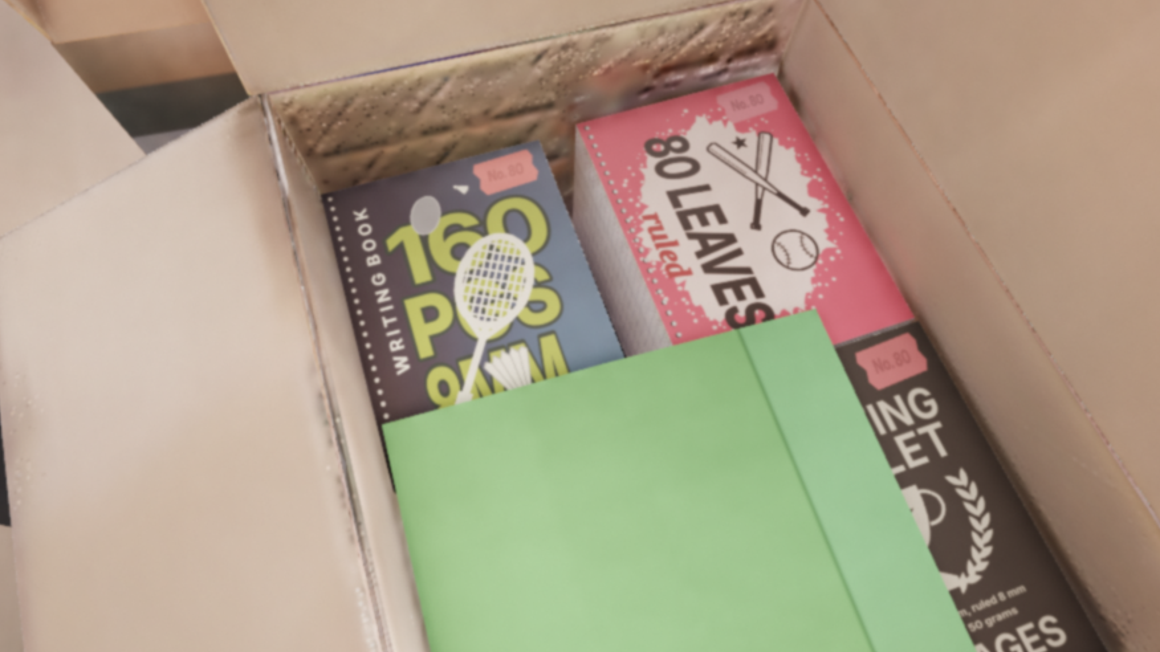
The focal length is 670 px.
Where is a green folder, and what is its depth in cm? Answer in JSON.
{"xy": [708, 561], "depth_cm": 34.4}
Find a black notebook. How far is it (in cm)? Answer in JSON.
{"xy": [1042, 623], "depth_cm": 34.4}
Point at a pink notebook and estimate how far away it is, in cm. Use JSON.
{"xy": [769, 232], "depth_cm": 42.0}
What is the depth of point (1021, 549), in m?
0.36
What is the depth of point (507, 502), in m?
0.35
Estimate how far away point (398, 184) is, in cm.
42.7
